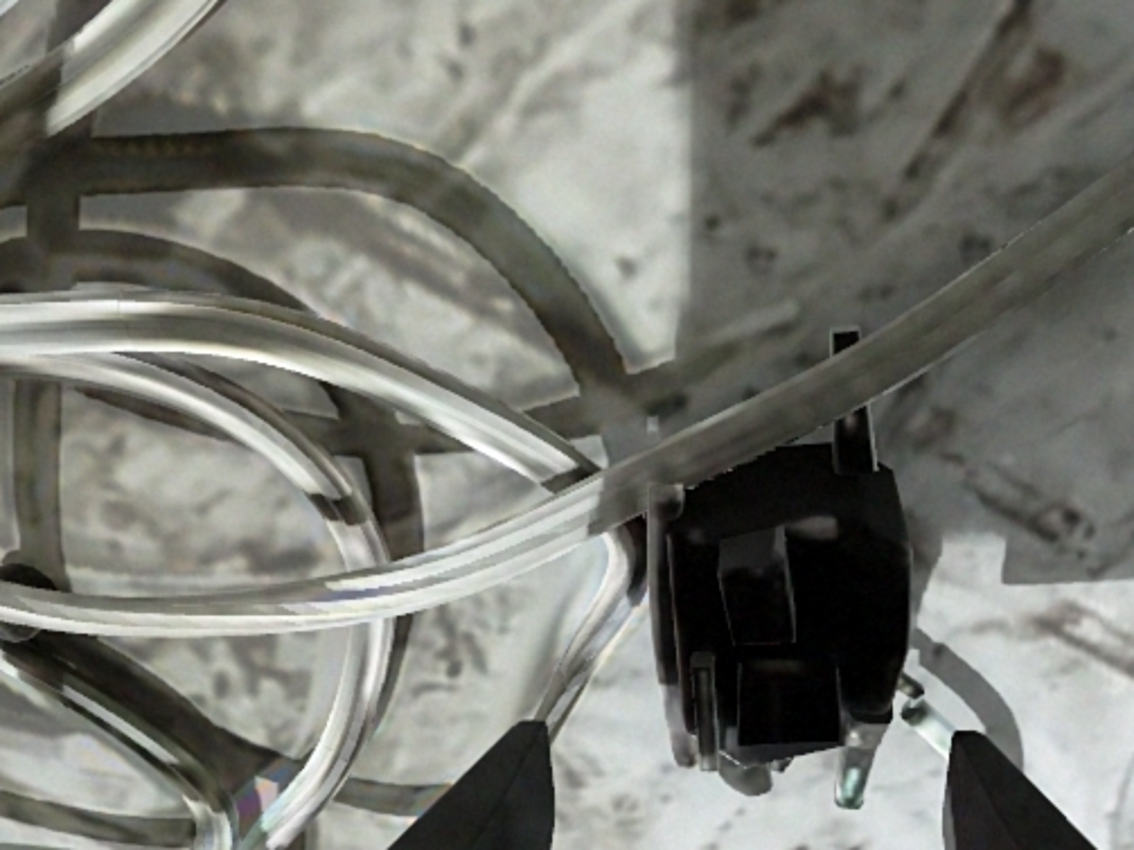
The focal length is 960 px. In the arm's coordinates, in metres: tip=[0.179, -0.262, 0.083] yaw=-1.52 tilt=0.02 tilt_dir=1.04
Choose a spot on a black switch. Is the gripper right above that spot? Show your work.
Black switch: at (790, 549)
Spot straight below the gripper: (748, 722)
Error right in the picture ≈ 0.004 m
Error up in the picture ≈ 0.024 m
Picture right, in the arm's axes = (cos(yaw), sin(yaw)) = (cos(-1.52), sin(-1.52)) = (0.051, -0.999)
Picture up, in the arm's axes = (-sin(yaw), cos(yaw)) = (0.999, 0.051)
Move = error right * picture right + error up * picture up = 0.004 * (0.051, -0.999) + 0.024 * (0.999, 0.051) = (0.024, -0.003) m
Target = tip + move = (0.179, -0.262) + (0.024, -0.003) = (0.203, -0.265) m
Distance to move = sqrt(0.024^2 + (-0.003)^2) = 0.024 m
Lined up (within 0.02 m)? 0.024 >= 0.02, so no
